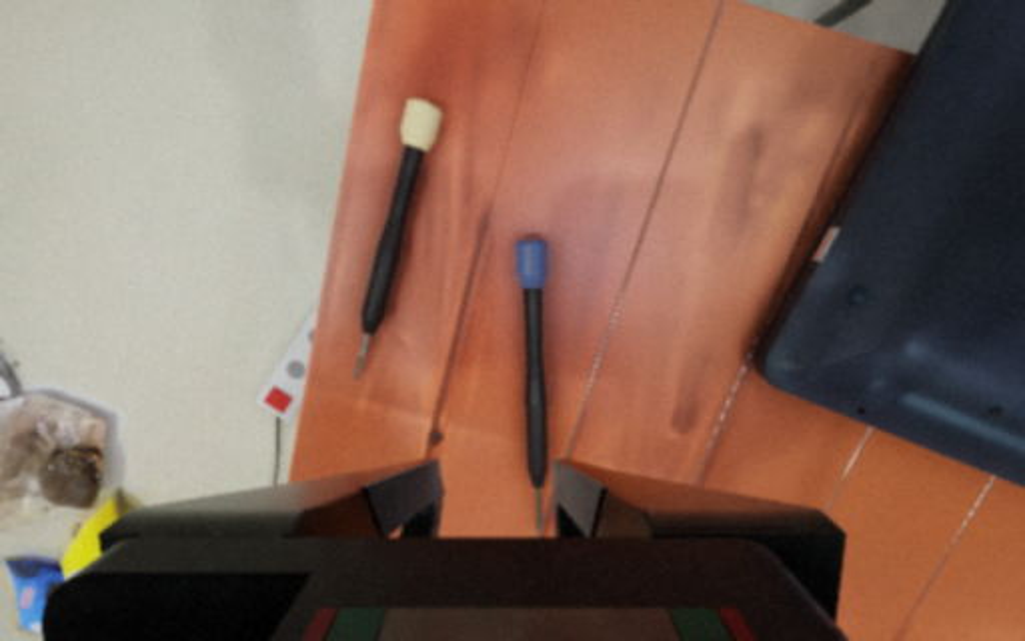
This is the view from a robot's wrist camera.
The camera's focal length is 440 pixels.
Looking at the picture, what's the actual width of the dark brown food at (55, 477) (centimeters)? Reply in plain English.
9.2 cm

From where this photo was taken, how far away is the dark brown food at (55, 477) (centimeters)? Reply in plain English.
Roughly 66.4 cm from the viewpoint.

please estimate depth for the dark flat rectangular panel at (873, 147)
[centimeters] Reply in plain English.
Depth: 15.5 cm.

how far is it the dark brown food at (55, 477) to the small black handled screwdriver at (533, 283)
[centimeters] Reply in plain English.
Roughly 89.2 cm in a straight line.

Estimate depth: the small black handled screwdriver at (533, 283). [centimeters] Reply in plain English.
Depth: 16.6 cm.

